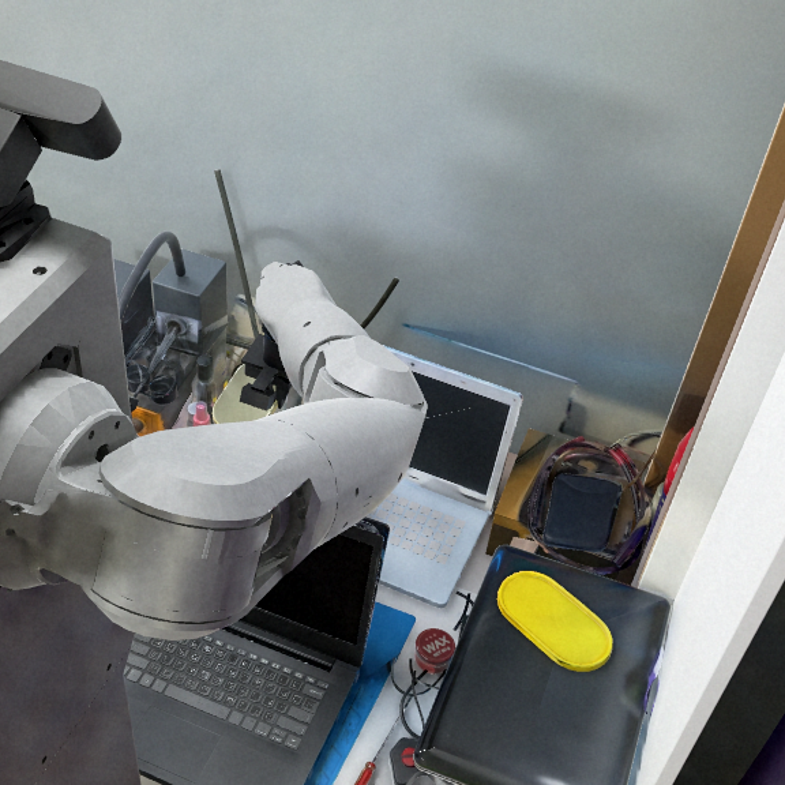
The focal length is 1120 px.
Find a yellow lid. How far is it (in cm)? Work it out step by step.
Pixel: (555, 611)
Endpoints: (506, 579), (604, 663)
Apparent size = √((604 − 506)² + (663 − 579)²) = 129 px
Actual size ≈ 16.6 cm
Depth = focal length × actual size ÷ apparent size = 1120 × 16.6 ÷ 129 = 144.1 cm
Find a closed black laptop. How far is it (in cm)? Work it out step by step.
Pixel: (488, 707)
Endpoints: (452, 654), (643, 718)
Apparent size = √((643 − 452)² + (718 − 654)²) = 201 px
Actual size ≈ 23.9 cm
Depth = focal length × actual size ÷ apparent size = 1120 × 23.9 ÷ 201 = 133.2 cm
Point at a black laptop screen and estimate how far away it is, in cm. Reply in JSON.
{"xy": [327, 641], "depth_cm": 152.2}
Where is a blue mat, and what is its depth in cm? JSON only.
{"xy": [385, 638], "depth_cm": 158.1}
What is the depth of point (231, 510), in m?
0.715
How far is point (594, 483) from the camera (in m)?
1.660
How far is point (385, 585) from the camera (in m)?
1.643
